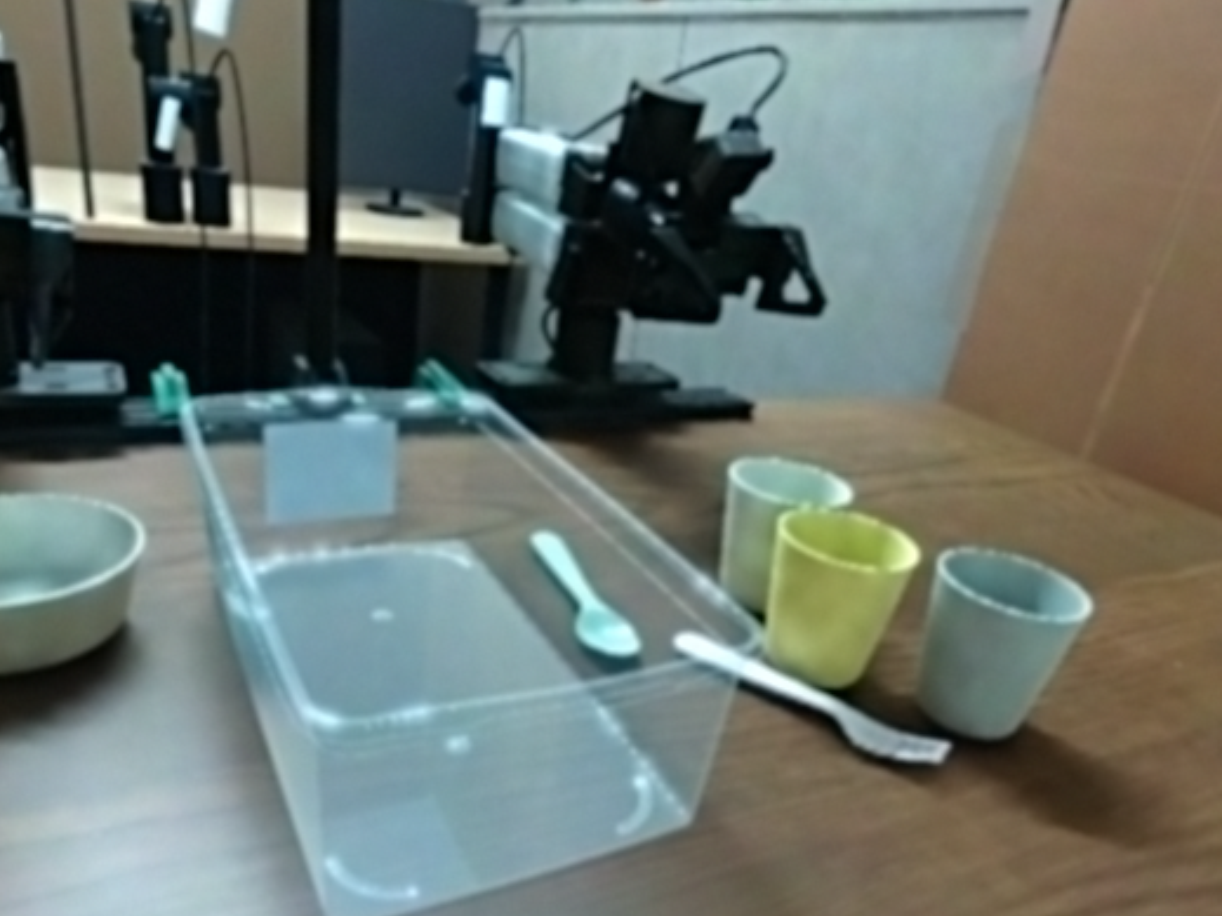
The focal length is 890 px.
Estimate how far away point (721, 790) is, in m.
0.42
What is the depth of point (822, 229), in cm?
136.0
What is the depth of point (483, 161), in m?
0.96
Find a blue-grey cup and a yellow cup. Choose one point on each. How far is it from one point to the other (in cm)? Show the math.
Blue-grey cup: pixel (987, 636), depth ≈ 45.1 cm
Yellow cup: pixel (827, 613), depth ≈ 47.8 cm
Offset across the image ≈ 7.4 cm
Depth offset = 47.8 - 45.1 = 2.7 cm
Straight-line distance = √(offset across the image² + depth offset²) = √(7.4² + 2.7²) = 7.9 cm
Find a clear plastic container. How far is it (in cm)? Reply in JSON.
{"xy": [538, 639], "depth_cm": 51.2}
